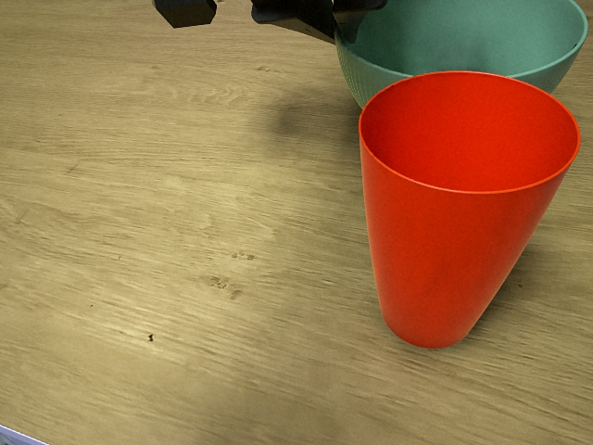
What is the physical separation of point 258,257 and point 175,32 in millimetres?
390

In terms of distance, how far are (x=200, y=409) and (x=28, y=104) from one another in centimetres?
40.8

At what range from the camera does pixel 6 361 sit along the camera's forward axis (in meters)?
0.28

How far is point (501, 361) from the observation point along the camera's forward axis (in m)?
0.25

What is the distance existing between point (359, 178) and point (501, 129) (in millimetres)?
152

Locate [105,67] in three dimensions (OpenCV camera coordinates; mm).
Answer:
(-221, -180, 535)

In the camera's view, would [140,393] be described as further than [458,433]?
Yes

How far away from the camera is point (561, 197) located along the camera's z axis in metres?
0.33

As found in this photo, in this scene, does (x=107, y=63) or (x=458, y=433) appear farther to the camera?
(x=107, y=63)

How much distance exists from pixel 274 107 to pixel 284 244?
0.567 feet

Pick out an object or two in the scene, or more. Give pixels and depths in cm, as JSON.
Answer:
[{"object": "red cup", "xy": [460, 152], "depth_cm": 23.8}]

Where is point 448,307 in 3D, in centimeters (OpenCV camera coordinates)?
(6.9, 3.9, 21.7)

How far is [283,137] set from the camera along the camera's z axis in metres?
0.41

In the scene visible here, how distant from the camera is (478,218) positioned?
0.17 meters

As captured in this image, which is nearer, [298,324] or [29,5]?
[298,324]

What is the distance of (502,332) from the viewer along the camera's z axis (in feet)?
0.87

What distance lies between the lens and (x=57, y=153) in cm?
42.4

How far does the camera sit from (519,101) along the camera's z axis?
8.12 inches
